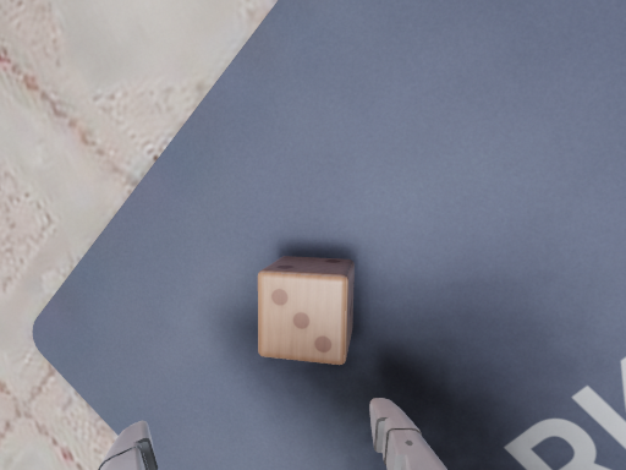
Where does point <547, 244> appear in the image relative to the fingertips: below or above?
above

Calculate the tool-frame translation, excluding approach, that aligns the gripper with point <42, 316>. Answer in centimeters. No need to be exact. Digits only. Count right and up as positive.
-13, -2

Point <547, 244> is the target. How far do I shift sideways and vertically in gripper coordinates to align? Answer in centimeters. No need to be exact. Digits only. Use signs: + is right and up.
8, 3

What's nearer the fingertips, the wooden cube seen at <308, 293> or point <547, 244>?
wooden cube seen at <308, 293>

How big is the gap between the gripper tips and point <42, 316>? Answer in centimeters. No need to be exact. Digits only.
15

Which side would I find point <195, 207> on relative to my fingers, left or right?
left

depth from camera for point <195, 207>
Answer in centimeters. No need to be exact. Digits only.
14

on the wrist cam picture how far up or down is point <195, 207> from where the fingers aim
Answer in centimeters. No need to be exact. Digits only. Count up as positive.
4

